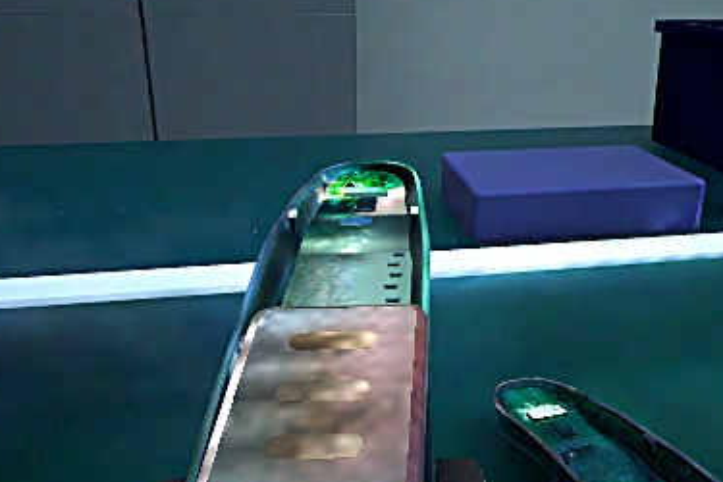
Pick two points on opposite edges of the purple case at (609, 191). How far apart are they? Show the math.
True size ≈ 21.7 cm
Edges: (441, 198), (705, 188)
Size in pixels = sqrt((705 - 441)^2 + (198 - 188)^2) = 264 px
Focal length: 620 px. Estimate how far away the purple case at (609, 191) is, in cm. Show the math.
Distance from the camera = focal length * true size / size in pixels = 620 * 21.7 / 264 = 51.0 cm
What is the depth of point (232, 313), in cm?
38.9
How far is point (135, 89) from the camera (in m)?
1.011
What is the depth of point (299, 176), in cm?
63.7
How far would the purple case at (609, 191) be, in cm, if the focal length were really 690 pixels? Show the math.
Distance from the camera = focal length * true size / size in pixels = 690 * 21.7 / 264 = 56.7 cm
